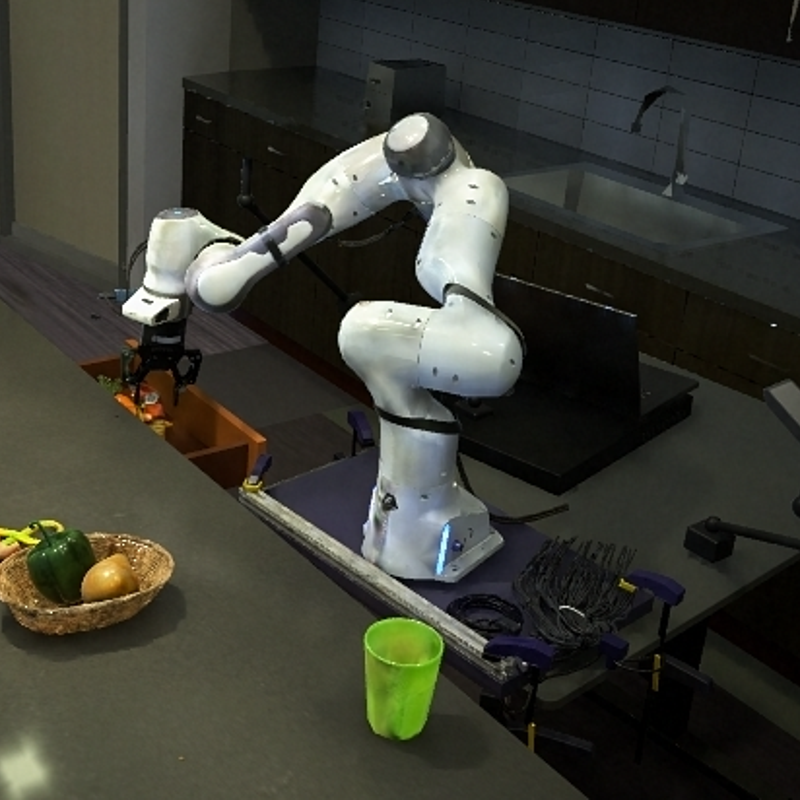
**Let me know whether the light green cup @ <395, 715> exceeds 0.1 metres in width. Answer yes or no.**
no

